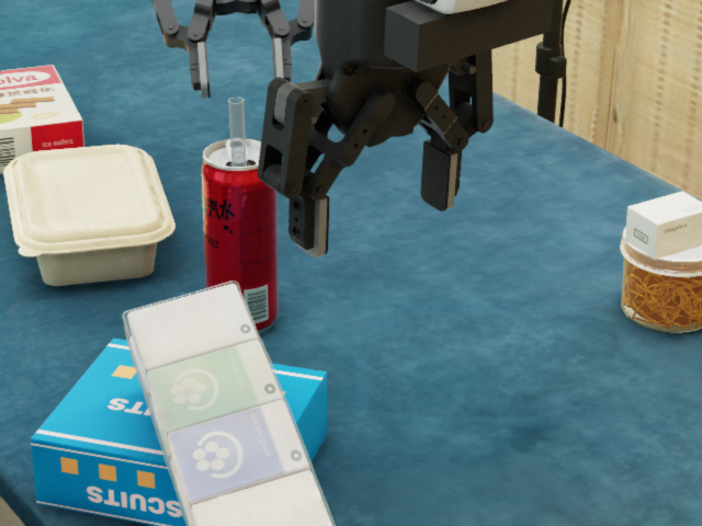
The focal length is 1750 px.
the beige lidded food container at (144, 256) depth value - 145 cm
the straw at (234, 103) distance from viewpoint - 129 cm
the small white box at (645, 219) observed depth - 135 cm
distance from camera to point (666, 26) - 243 cm
